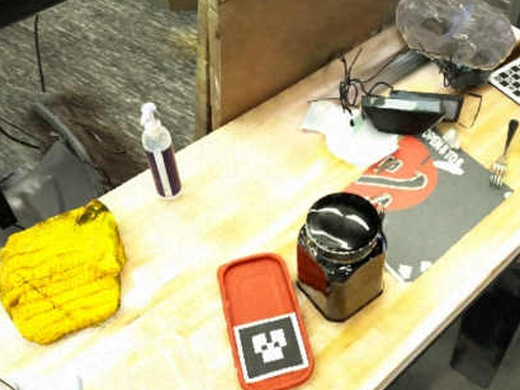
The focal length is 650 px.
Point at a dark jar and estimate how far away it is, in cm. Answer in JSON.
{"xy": [326, 273], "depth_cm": 95.0}
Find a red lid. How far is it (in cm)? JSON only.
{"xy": [269, 344], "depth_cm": 100.0}
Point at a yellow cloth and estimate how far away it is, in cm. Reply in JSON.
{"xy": [62, 267], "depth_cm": 104.4}
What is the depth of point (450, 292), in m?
1.08
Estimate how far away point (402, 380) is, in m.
1.99
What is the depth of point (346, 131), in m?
1.32
